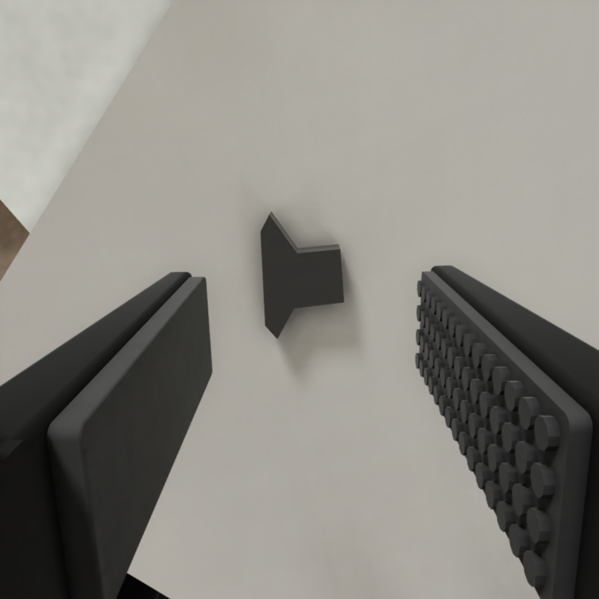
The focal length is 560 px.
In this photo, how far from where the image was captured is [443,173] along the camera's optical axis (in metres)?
0.155

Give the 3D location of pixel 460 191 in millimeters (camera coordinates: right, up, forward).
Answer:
(45, 30, 156)

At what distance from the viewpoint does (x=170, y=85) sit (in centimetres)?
15.0

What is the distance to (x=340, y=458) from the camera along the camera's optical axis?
17.7 centimetres

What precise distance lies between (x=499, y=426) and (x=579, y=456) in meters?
0.014

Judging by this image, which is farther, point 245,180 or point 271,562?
point 271,562

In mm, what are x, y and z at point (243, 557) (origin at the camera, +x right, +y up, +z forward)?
(-19, -86, 186)

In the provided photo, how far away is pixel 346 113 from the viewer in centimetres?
15.1

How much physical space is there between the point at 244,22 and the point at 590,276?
11.9 cm

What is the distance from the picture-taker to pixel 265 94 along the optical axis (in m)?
0.150

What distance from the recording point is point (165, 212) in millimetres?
159

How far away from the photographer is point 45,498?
0.048m

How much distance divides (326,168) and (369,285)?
0.035m

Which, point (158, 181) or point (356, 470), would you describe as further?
point (356, 470)

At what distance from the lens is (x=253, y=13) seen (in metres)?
0.146

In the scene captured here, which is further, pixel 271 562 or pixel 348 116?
pixel 271 562
